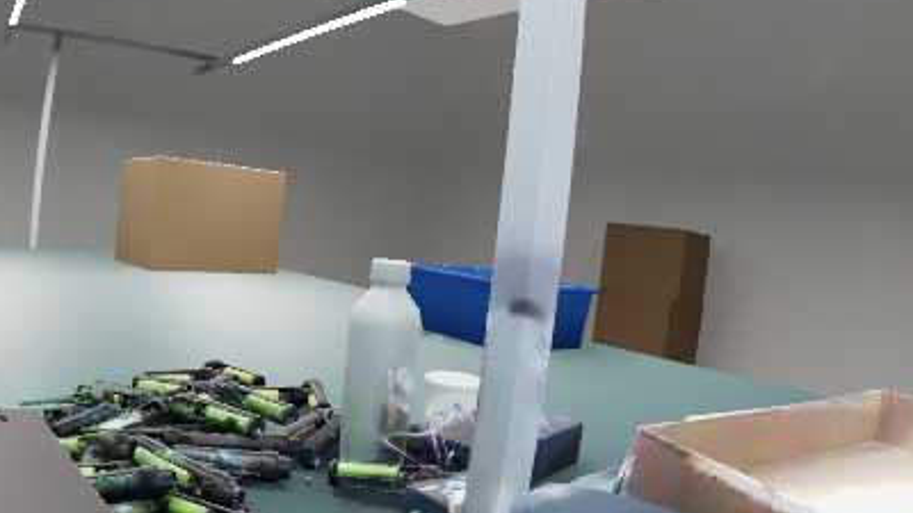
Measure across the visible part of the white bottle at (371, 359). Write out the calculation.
Real size ≈ 6.4 cm
Endpoints: (345, 357), (417, 365)
Size in pixels = √((417 - 345)² + (365 - 357)²) = 72 px
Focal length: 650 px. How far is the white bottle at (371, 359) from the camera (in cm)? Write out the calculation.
Depth = focal length · real size / size in pixels = 650 · 6.4 / 72 = 57.8 cm
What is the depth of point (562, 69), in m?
0.40
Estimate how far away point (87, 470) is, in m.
0.43
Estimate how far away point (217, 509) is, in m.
0.41
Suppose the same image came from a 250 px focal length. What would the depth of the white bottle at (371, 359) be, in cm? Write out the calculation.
Depth = focal length · real size / size in pixels = 250 · 6.4 / 72 = 22.2 cm
